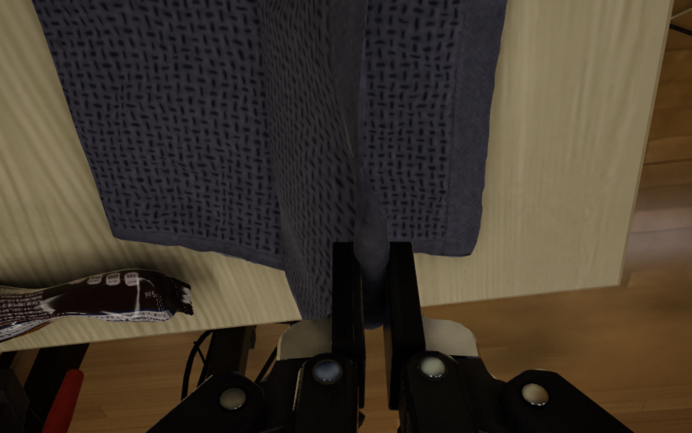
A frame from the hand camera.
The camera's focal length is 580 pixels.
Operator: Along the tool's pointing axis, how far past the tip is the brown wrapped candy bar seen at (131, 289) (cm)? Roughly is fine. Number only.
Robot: 8
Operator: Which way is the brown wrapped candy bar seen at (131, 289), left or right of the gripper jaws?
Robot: left
